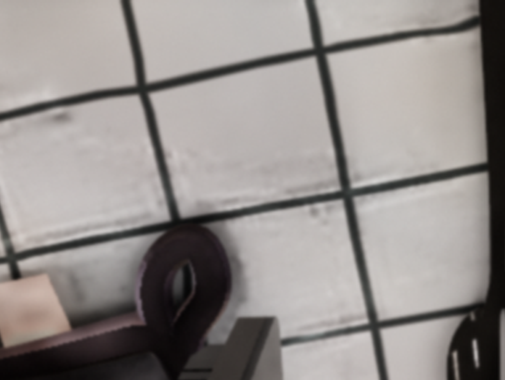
gripper centering move for the spot at [486, 95] (cm) = right by 2.5; up by 3.9
gripper move toward the spot at [203, 232] (cm) = left by 4.9; up by 0.3; forward by 8.1
the black spoon distance along gripper axis (cm) = 8.1
lateral correction for the spot at [497, 322] = right
